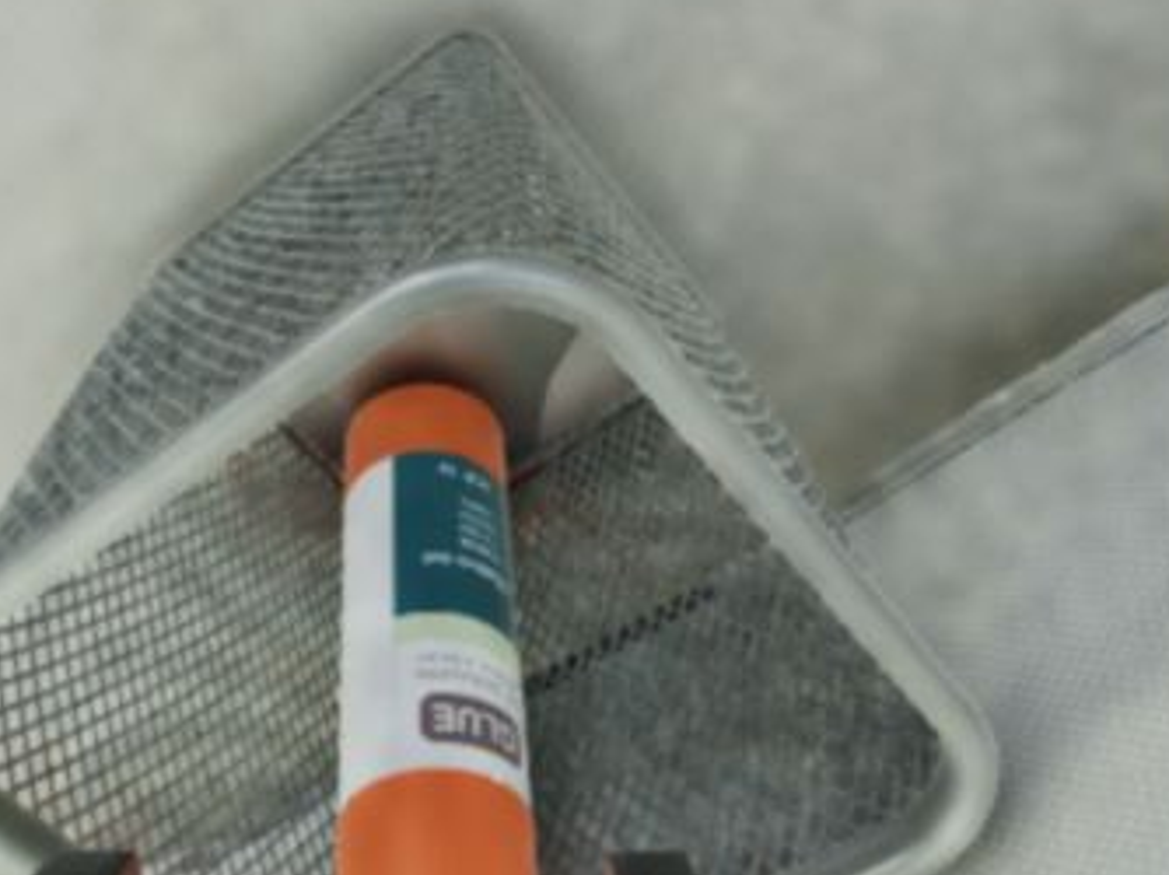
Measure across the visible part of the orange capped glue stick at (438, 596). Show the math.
Physical size ≈ 2.5 cm
Edges: (343, 599), (514, 595)
Apparent size = sqrt((514 - 343)^2 + (599 - 595)^2) = 171 px
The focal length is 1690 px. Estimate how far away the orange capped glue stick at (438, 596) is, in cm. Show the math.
Depth = focal length * physical size / apparent size = 1690 * 2.5 / 171 = 24.7 cm
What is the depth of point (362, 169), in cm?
21.0
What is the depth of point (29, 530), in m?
0.185
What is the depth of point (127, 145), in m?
0.256
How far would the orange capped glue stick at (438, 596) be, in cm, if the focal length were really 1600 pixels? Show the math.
Depth = focal length * physical size / apparent size = 1600 * 2.5 / 171 = 23.4 cm
